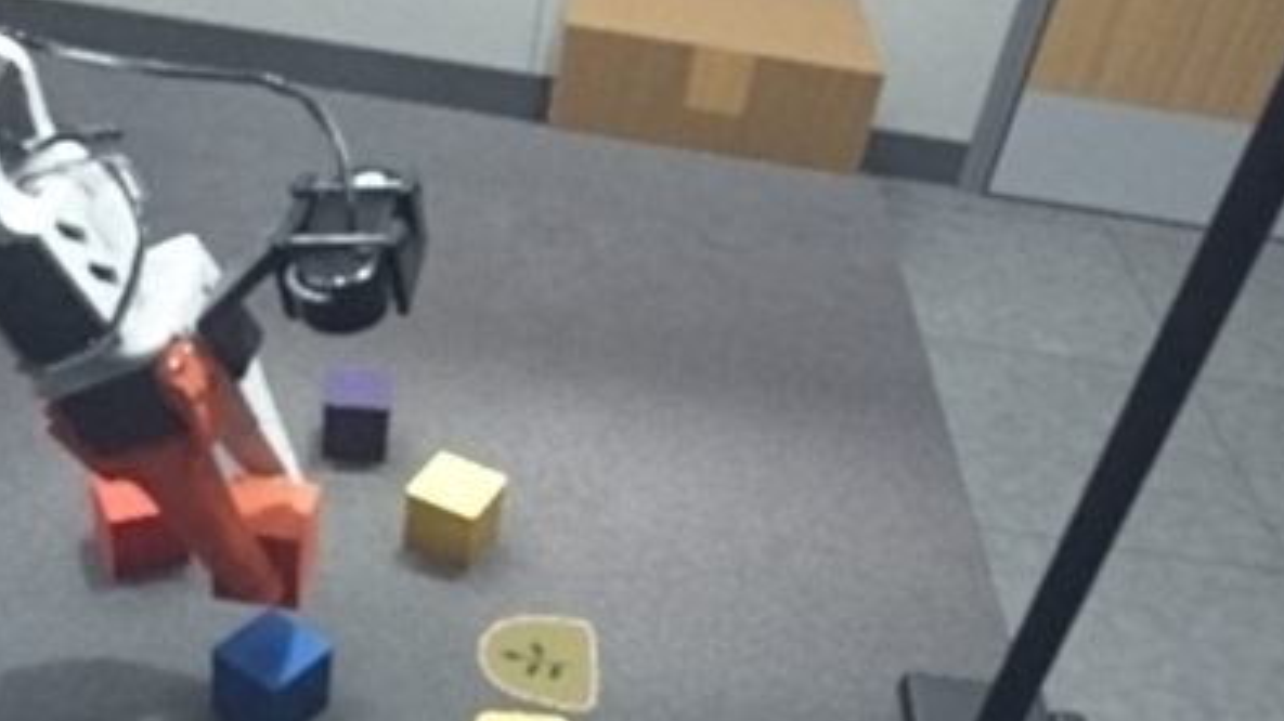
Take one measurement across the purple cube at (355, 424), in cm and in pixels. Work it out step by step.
Physical size ≈ 3.9 cm
Endpoints: (353, 461), (358, 370)
Size in pixels = √((358 − 353)² + (461 − 370)²) = 91 px
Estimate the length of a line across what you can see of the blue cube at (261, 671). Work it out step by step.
Physical size ≈ 4.4 cm
Endpoints: (219, 643), (321, 710)
Size in pixels = √((321 − 219)² + (710 − 643)²) = 122 px
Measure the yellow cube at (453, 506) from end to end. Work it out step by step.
Physical size ≈ 4.1 cm
Endpoints: (433, 558), (471, 464)
Size in pixels = √((471 − 433)² + (558 − 464)²) = 101 px
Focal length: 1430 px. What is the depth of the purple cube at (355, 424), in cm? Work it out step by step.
Distance from the camera = focal length × physical size ÷ size in pixels = 1430 × 3.9 ÷ 91 = 61.3 cm
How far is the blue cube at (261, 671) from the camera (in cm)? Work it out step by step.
Distance from the camera = focal length × physical size ÷ size in pixels = 1430 × 4.4 ÷ 122 = 51.6 cm
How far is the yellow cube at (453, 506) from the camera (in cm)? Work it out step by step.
Distance from the camera = focal length × physical size ÷ size in pixels = 1430 × 4.1 ÷ 101 = 58.0 cm
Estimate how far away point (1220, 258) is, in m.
0.399
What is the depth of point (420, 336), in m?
0.709
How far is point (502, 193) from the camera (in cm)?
84.4
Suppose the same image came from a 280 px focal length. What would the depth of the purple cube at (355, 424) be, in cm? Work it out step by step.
Distance from the camera = focal length × physical size ÷ size in pixels = 280 × 3.9 ÷ 91 = 12.0 cm
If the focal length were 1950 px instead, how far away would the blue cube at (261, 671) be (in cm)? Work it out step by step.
Distance from the camera = focal length × physical size ÷ size in pixels = 1950 × 4.4 ÷ 122 = 70.3 cm
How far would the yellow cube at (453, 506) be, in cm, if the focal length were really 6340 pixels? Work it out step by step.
Distance from the camera = focal length × physical size ÷ size in pixels = 6340 × 4.1 ÷ 101 = 257.4 cm
